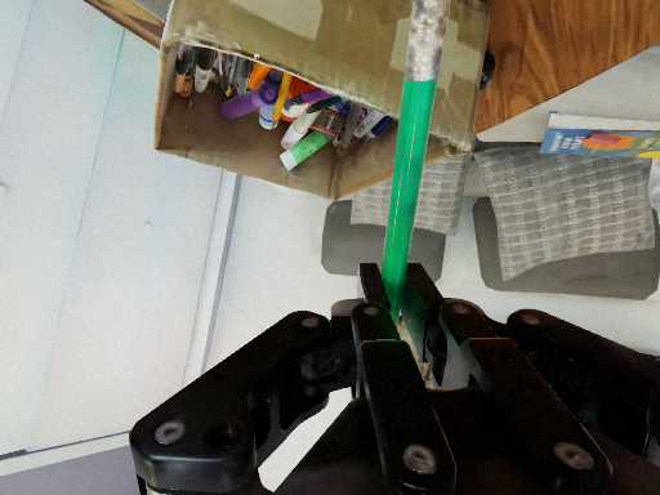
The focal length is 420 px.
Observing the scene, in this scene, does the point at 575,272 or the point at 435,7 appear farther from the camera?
the point at 575,272

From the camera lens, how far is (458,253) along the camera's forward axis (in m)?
2.068

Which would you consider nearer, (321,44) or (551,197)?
(321,44)

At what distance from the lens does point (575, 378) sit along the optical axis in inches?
4.55

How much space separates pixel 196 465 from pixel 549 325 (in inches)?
3.78

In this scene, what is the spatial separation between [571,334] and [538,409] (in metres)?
0.042

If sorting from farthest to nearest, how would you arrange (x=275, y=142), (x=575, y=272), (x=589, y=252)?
1. (x=575, y=272)
2. (x=589, y=252)
3. (x=275, y=142)

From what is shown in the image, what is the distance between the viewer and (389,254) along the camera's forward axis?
14.8 cm

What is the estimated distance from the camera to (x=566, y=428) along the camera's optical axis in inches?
3.00

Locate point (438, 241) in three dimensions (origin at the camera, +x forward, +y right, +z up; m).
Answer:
(2.024, 0.519, 0.028)

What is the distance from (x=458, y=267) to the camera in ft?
6.742

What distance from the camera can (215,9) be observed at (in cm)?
22.5

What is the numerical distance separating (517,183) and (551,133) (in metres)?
0.544

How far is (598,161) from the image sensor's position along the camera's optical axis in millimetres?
1288

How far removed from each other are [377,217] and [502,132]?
2.844ft

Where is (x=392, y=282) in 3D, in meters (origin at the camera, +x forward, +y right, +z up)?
(0.155, 0.023, -0.013)

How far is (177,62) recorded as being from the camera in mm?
342
